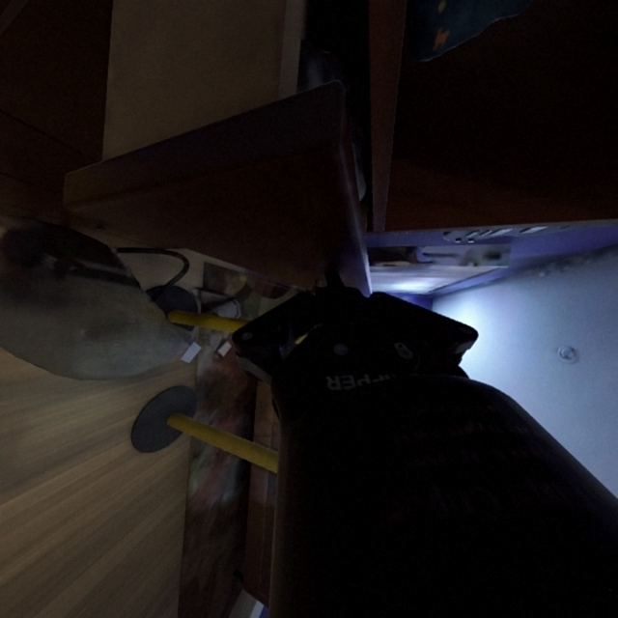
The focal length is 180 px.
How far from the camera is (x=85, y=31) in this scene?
0.101 metres

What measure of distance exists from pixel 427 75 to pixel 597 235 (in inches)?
65.93

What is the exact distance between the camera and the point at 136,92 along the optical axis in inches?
3.03

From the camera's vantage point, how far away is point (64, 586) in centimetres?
75.1

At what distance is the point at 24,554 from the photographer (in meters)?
0.654

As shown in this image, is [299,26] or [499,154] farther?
[499,154]

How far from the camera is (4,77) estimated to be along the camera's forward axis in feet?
0.421

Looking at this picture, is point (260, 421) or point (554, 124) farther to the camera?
point (260, 421)

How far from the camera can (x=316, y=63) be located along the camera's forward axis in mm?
168

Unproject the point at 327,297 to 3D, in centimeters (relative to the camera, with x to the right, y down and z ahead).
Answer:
(1.2, -0.7, 11.8)

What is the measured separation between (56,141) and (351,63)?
430 millimetres

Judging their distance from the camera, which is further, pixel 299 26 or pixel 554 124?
pixel 554 124

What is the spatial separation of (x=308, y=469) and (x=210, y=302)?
140.6 centimetres

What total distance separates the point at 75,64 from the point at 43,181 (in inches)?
10.29

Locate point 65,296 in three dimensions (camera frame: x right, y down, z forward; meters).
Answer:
(-0.576, -0.029, 0.430)

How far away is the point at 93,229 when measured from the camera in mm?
449

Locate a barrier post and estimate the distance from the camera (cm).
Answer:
(163,422), 102.0 cm

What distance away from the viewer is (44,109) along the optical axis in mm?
149
